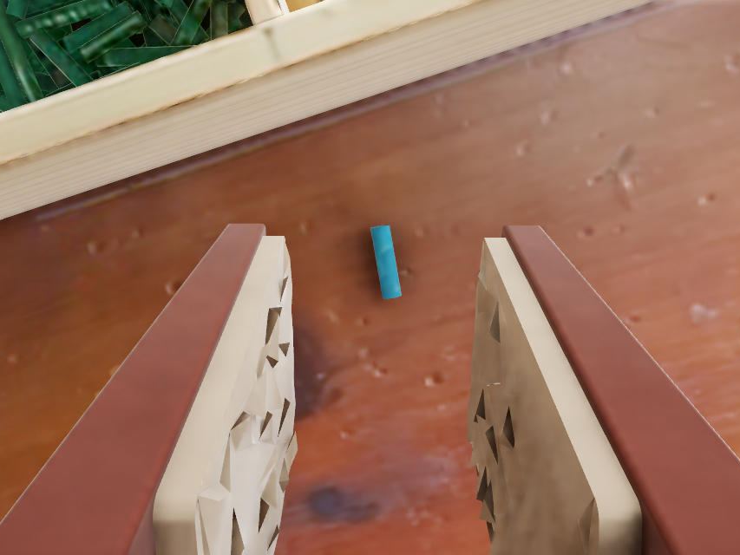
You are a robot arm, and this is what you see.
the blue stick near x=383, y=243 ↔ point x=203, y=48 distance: 6.7 centimeters.
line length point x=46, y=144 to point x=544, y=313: 6.3 centimeters.
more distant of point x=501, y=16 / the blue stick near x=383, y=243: The blue stick near x=383, y=243.
